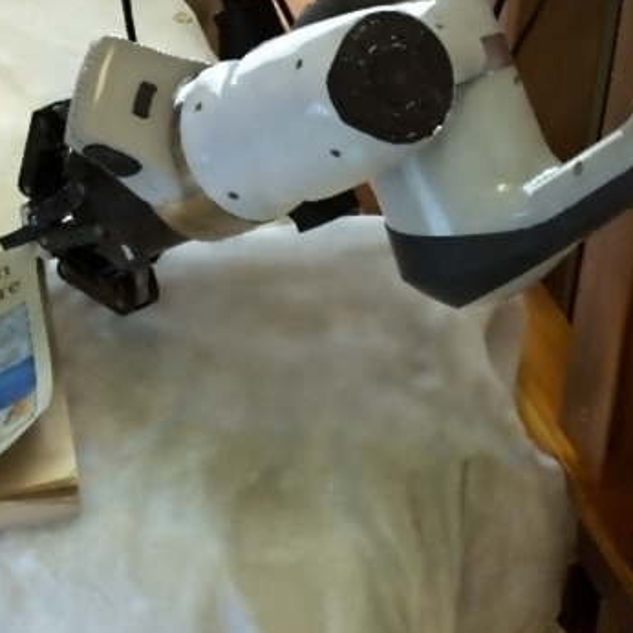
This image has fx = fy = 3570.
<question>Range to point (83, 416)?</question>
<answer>6.5ft, roughly.</answer>
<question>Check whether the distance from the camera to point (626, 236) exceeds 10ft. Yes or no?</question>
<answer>No</answer>
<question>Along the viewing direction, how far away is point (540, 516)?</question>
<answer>6.8ft, roughly.</answer>
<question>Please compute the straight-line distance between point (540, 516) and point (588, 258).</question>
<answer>That's roughly 0.5ft.</answer>
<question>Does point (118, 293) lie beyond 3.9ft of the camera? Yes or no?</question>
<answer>Yes</answer>
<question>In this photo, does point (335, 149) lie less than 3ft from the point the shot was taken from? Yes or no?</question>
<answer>No</answer>
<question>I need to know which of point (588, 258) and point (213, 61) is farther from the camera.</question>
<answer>Point (213, 61) is deeper.</answer>
